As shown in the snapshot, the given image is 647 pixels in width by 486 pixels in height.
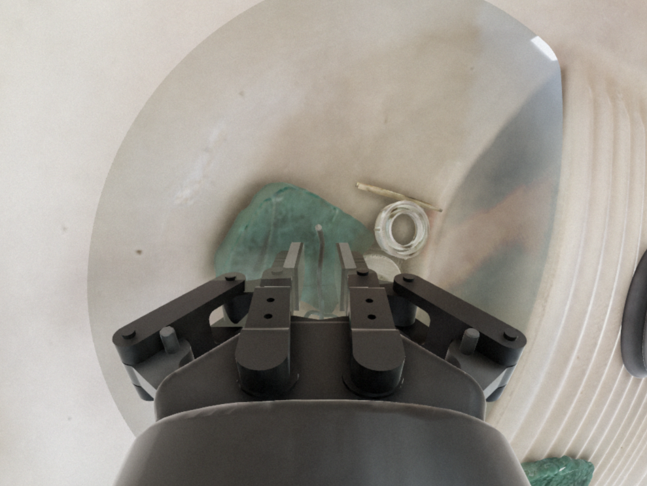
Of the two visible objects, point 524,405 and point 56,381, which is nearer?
point 56,381

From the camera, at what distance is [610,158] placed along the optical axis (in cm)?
11.3

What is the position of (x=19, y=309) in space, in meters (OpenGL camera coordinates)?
(-0.118, -0.025, -0.064)

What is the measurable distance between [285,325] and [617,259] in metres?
0.20

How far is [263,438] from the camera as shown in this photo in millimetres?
23

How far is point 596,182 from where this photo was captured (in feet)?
0.39

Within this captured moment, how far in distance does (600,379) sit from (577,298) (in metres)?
0.07

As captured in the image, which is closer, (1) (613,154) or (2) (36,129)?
(2) (36,129)

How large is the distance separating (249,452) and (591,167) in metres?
0.21

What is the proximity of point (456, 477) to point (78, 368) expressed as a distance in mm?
151

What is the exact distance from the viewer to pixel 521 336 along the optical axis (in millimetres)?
71

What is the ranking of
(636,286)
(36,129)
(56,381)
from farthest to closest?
(636,286)
(56,381)
(36,129)

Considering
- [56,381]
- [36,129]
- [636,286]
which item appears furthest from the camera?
[636,286]

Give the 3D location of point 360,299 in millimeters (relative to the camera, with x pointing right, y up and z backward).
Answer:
(11, -17, -87)

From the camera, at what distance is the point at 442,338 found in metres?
0.09

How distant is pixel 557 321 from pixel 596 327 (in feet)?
0.13

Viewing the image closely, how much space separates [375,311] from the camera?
81 millimetres

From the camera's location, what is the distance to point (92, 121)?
0.254 feet

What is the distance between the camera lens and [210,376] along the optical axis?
2.41 inches

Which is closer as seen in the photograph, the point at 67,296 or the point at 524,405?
the point at 67,296

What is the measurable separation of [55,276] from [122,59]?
9.0 centimetres

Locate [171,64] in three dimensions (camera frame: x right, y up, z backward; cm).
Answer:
(-6.4, 7.5, -9.2)

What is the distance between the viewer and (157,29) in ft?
0.25
